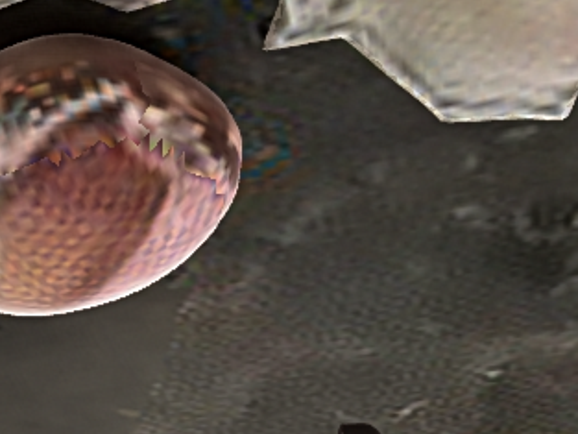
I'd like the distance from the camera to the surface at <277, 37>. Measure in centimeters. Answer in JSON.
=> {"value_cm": 13.6}
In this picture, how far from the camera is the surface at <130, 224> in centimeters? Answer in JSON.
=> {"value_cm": 13.4}
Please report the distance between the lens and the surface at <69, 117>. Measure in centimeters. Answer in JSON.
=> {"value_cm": 13.1}
